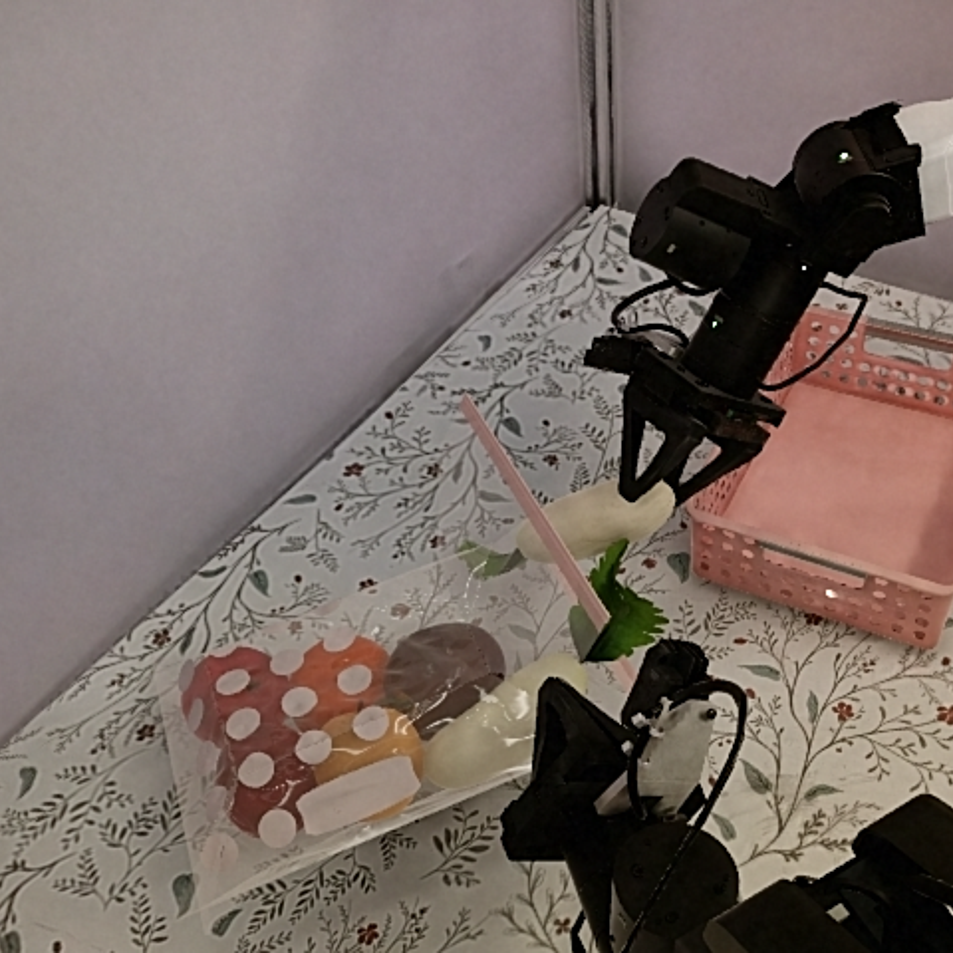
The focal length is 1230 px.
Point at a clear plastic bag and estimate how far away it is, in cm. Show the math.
Pixel: (272, 729)
Edge pixels: (176, 792), (563, 544)
Apparent size = √((563 − 176)² + (792 − 544)²) = 460 px
Actual size ≈ 31.4 cm
Depth = focal length × actual size ÷ apparent size = 1230 × 31.4 ÷ 460 = 84.0 cm
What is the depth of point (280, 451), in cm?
114.3
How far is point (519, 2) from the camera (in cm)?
122.3
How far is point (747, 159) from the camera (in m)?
1.36
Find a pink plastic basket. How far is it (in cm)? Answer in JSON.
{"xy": [876, 550], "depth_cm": 100.1}
